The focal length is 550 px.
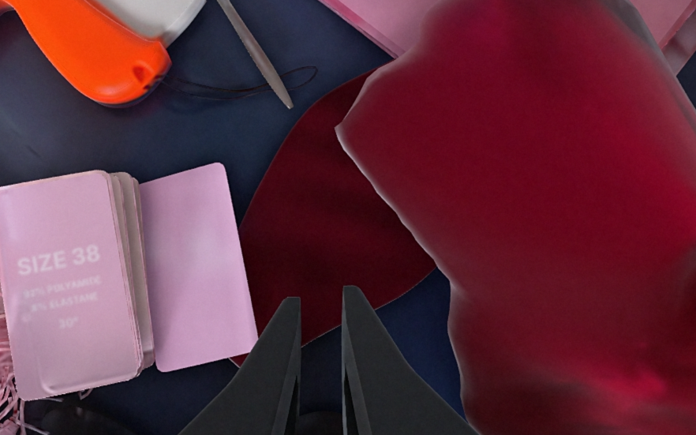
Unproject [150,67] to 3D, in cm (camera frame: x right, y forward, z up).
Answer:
(-8.8, 24.2, 6.7)

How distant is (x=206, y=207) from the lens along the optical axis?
0.251 m

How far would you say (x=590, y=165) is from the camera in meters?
0.133

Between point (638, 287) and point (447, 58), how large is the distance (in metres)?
0.087

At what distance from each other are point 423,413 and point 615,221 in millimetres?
81

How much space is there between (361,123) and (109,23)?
0.420 feet

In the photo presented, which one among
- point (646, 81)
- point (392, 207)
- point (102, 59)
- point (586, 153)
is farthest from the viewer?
point (102, 59)

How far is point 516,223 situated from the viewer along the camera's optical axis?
0.494ft

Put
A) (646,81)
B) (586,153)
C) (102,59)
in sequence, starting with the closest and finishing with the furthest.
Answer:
1. (586,153)
2. (646,81)
3. (102,59)

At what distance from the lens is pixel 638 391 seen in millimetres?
157

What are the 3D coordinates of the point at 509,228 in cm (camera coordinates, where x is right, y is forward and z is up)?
(4.4, 15.4, -0.3)

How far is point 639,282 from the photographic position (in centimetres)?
13.3

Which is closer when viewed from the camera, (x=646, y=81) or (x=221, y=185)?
(x=646, y=81)

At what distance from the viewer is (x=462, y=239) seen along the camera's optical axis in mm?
175

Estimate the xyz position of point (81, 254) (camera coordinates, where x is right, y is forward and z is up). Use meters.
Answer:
(-0.110, 0.228, -0.015)

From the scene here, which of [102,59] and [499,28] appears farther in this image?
[102,59]

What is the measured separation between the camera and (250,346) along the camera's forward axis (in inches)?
9.47

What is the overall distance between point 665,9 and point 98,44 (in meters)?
0.269

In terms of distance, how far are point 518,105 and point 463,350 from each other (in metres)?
0.100

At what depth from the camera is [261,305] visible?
248mm

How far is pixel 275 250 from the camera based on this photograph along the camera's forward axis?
0.249 meters

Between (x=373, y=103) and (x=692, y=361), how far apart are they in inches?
4.82

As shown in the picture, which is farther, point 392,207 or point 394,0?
point 394,0
